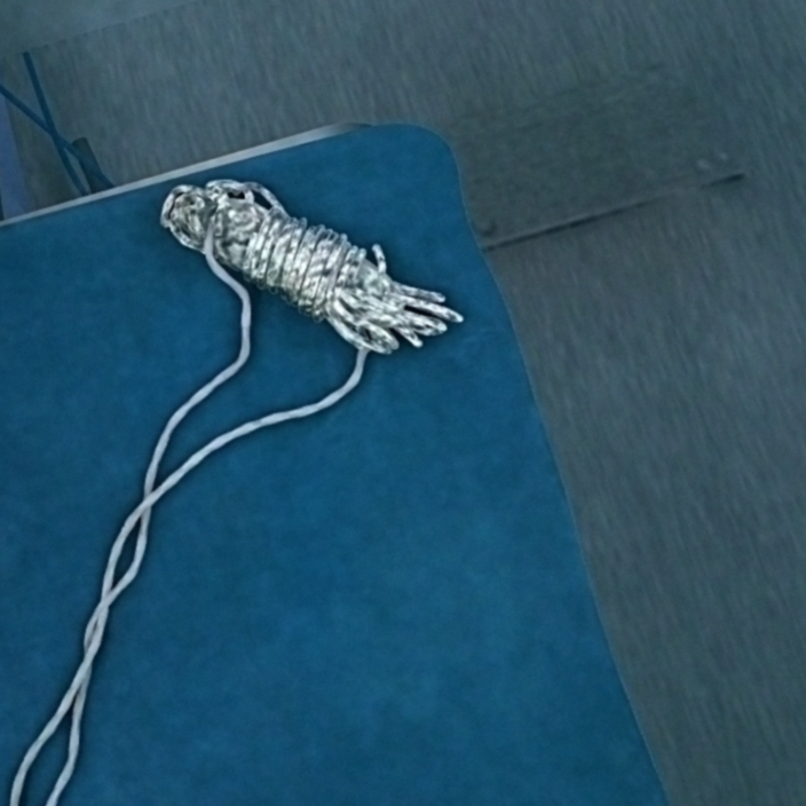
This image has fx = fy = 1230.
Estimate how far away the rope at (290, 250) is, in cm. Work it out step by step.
Actual span: about 17.7 cm
Edges: (181, 185), (432, 335)
Apparent span = sqrt((432 - 181)^2 + (335 - 185)^2) = 292 px
Distance from the camera = focal length * actual span / apparent span = 1230 * 17.7 / 292 = 74.6 cm
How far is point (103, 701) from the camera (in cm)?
69.8
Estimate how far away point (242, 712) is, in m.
0.691
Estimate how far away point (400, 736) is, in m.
0.681
